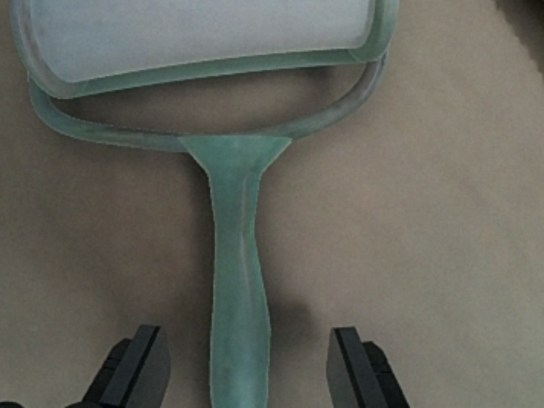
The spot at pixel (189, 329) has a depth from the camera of 12.5 cm.
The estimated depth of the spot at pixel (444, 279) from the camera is 12.7 cm.
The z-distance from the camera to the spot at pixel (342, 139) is 12.2 cm.
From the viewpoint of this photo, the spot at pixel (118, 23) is 7.6 cm away.
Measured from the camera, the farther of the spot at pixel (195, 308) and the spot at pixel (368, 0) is the spot at pixel (195, 308).
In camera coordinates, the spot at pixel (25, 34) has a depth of 7.0 cm.
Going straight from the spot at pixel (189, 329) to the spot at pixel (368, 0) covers 12.0 cm.
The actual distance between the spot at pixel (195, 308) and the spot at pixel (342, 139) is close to 7.8 cm.
